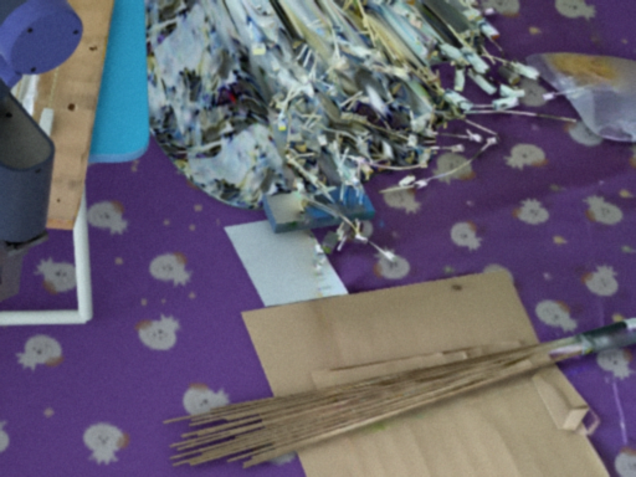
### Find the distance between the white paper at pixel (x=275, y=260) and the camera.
2.48 metres

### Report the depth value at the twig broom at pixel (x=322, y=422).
2.32 metres

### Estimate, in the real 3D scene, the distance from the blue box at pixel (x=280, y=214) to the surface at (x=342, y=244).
0.07 metres

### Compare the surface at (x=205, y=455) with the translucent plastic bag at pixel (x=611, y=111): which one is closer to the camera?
the surface at (x=205, y=455)

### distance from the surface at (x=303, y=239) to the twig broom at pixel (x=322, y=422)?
0.25 metres

